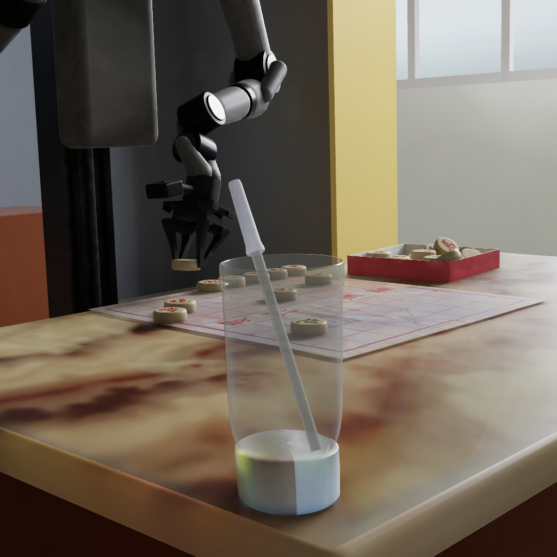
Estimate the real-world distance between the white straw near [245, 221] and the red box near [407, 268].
0.95 m
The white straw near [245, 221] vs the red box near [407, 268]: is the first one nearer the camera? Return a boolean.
True
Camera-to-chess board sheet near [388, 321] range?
1.19 m
